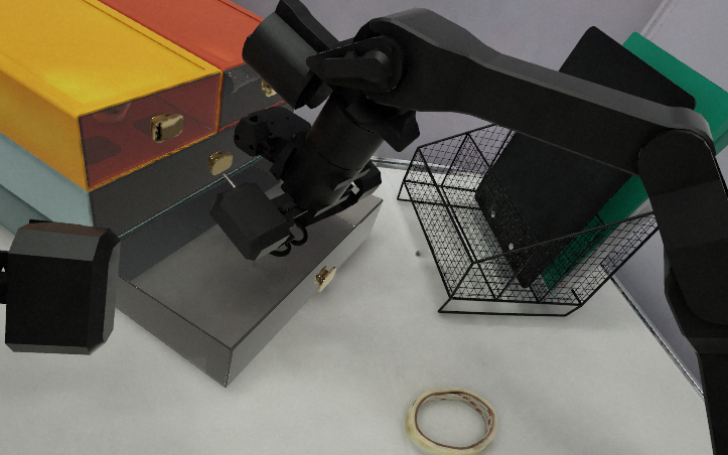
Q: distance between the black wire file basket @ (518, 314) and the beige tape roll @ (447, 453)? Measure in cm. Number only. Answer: 26.7
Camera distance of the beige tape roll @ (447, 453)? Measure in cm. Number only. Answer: 47.2
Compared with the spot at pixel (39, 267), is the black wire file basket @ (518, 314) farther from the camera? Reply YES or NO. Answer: YES
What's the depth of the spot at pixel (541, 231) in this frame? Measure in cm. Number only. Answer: 64.2
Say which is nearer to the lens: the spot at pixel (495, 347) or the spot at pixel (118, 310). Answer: spot at pixel (118, 310)
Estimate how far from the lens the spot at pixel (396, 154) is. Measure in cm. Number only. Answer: 97.3
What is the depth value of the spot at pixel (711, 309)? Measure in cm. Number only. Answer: 27.1
